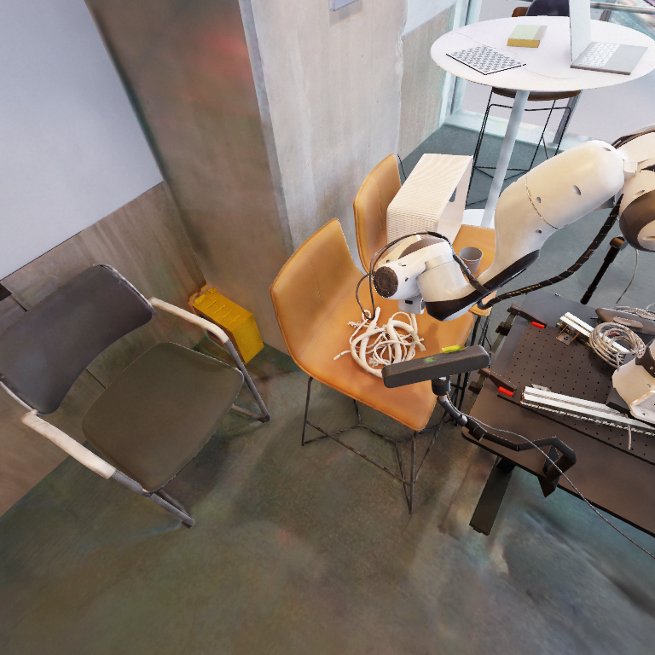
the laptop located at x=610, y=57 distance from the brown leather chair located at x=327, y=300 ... 156 centimetres
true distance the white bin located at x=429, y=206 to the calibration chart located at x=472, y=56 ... 110 centimetres
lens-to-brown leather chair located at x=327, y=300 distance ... 128 centimetres
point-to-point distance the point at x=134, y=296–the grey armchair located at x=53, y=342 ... 29 centimetres
